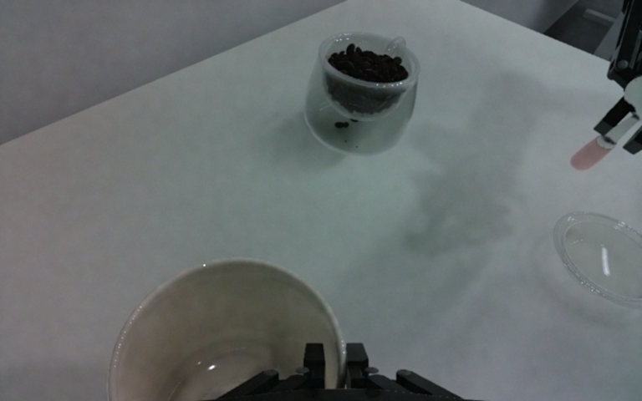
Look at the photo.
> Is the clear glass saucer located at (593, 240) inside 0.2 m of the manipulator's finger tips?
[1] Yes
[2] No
2
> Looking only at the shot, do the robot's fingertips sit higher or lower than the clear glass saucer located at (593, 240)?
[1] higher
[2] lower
2
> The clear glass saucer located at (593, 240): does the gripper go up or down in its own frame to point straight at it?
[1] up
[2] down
1
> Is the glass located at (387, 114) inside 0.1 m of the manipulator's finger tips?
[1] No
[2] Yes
1
